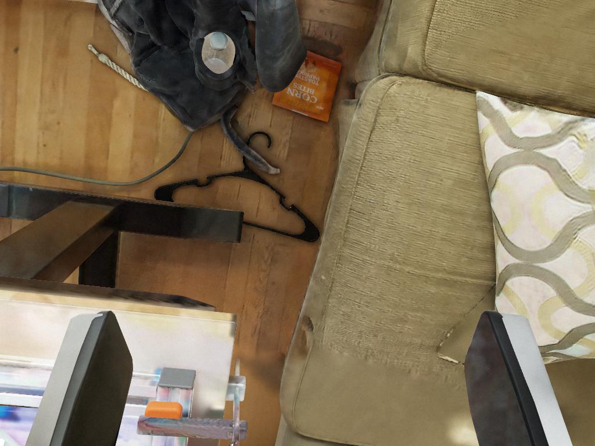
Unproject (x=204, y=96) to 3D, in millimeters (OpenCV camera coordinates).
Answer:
(-201, -275, 1159)

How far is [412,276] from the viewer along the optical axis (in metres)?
0.857

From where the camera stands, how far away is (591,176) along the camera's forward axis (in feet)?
2.372

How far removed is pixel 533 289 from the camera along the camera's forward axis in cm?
78.9

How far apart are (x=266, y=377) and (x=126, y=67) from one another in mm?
848

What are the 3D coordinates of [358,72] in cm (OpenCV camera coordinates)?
(13.5, -33.2, 117.3)

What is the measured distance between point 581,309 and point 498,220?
0.555 ft

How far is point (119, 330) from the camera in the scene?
0.342 ft

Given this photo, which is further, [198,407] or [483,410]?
[198,407]

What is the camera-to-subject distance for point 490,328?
9.7cm

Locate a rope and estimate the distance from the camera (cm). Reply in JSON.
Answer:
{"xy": [105, 60], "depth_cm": 118.9}

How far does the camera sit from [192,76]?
3.712 ft

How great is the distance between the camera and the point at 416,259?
0.850 meters

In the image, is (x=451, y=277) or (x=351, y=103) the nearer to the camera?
(x=451, y=277)

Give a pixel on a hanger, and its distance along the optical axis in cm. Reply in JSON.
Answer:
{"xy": [313, 235], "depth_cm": 132.6}

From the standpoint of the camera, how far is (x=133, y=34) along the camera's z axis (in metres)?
1.121

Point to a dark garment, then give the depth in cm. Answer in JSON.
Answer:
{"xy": [176, 32], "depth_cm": 106.9}

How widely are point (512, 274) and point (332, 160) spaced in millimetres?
586

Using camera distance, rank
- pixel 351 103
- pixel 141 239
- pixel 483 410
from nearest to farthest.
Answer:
1. pixel 483 410
2. pixel 351 103
3. pixel 141 239

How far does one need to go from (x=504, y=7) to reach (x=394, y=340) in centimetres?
54.1
